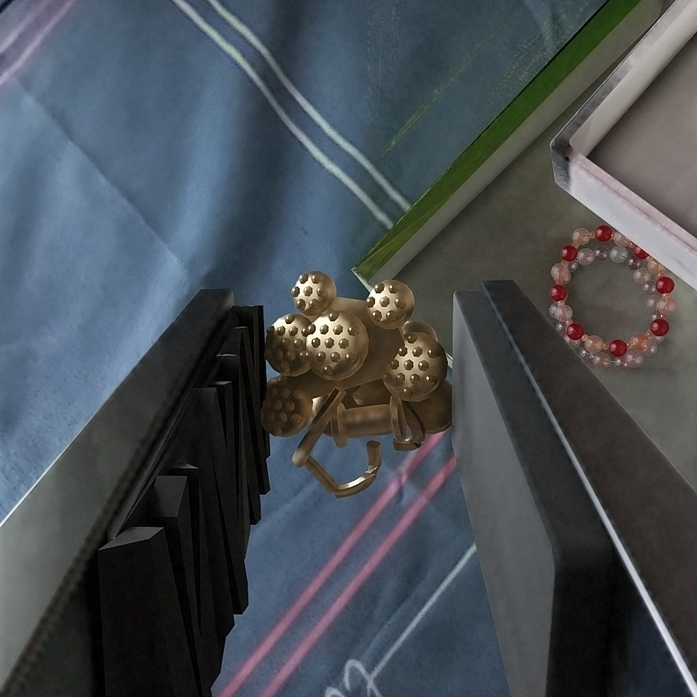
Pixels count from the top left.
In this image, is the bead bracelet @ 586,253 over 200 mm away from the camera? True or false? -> True.
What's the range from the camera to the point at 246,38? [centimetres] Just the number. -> 40.3
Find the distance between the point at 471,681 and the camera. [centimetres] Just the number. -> 33.6
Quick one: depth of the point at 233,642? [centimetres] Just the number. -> 35.6
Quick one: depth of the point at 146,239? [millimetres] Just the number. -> 402
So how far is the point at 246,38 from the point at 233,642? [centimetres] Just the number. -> 30.9
